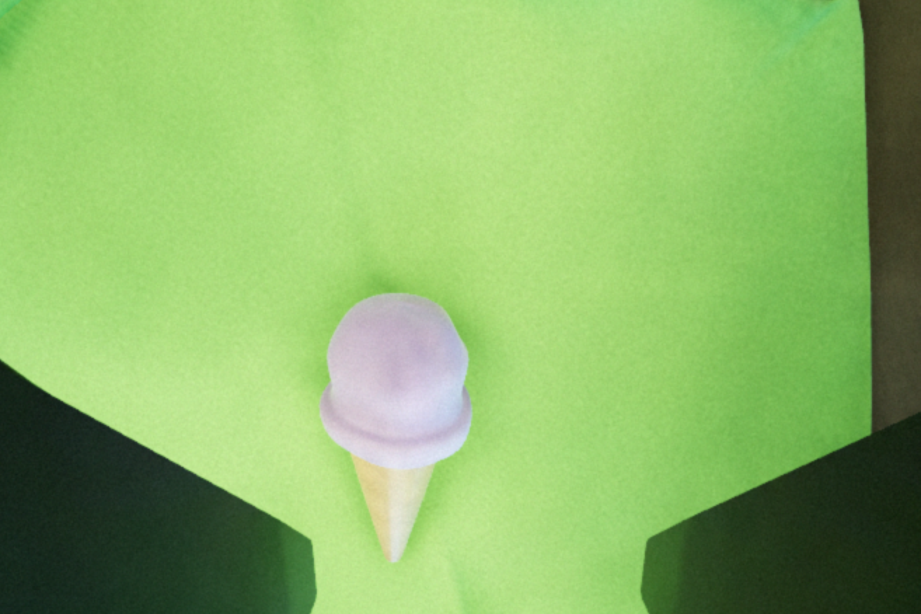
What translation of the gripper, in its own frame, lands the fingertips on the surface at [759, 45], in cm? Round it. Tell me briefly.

The gripper should go 7cm right, 10cm up and 8cm forward.

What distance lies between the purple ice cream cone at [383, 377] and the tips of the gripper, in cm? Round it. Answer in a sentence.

The purple ice cream cone at [383, 377] lies roughly 5cm from the fingertips.

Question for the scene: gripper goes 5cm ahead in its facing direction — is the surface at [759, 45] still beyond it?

Yes.

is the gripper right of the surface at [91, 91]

Yes.

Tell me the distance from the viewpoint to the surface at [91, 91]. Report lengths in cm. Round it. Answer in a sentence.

Relative to the camera, the surface at [91, 91] sits at a depth of 14cm.

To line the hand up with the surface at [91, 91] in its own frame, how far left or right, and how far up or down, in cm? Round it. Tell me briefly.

Move 10cm left and 9cm up.

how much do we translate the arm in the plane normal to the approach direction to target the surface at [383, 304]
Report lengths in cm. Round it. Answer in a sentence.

In its own frame, the gripper should go toward the surface at [383, 304] by 2cm left and 4cm up.

